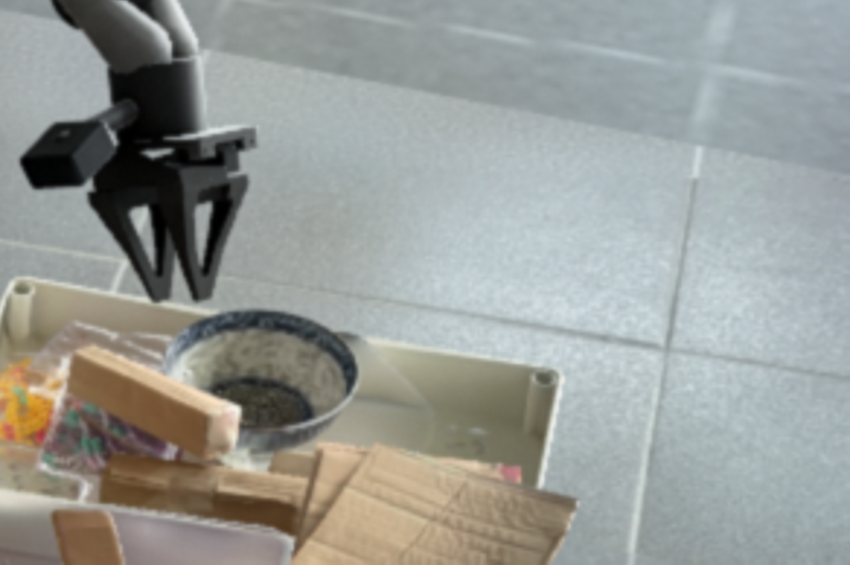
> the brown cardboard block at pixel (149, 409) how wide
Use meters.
Around 0.03 m.
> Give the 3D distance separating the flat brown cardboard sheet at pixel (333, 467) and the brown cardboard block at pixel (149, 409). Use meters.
Around 0.15 m.
